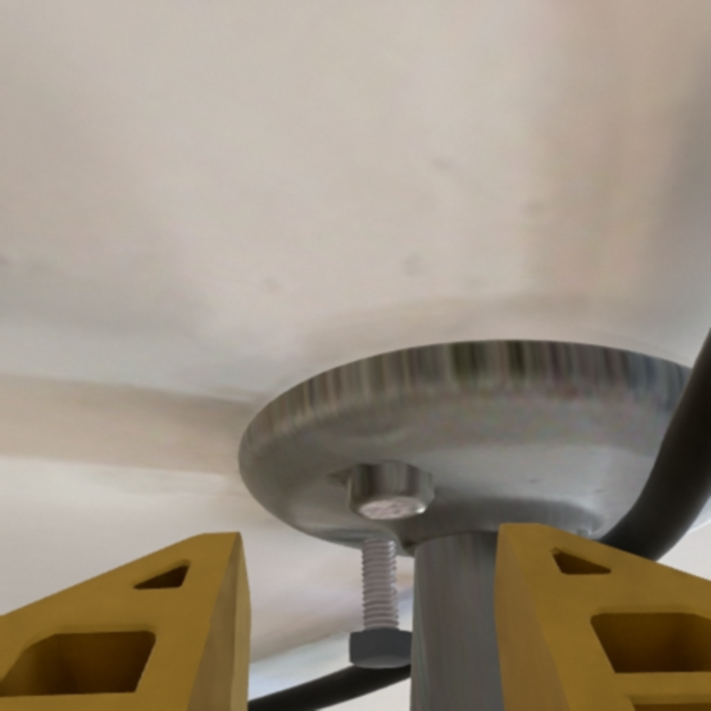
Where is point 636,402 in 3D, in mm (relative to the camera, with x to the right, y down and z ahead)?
(32, 5, 97)

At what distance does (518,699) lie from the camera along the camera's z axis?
83 millimetres

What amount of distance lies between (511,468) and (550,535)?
19 millimetres

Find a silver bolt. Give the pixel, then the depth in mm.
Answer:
[393, 499], 106 mm

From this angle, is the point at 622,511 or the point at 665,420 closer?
the point at 665,420

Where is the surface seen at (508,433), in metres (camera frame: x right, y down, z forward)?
(0.018, 0.009, 0.098)

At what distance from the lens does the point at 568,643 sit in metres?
0.07

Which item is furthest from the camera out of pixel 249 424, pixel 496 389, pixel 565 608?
pixel 249 424

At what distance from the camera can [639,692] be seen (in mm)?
60

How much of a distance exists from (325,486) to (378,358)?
2.4 cm

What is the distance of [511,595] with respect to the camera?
86 millimetres

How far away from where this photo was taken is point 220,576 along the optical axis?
8.0cm

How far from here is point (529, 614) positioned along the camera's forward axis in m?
0.08

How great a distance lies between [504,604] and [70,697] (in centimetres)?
4.7

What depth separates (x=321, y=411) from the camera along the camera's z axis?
4.09 inches

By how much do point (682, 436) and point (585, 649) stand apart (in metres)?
0.03

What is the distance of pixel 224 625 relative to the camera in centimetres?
8.0

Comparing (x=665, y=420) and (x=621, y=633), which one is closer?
(x=621, y=633)
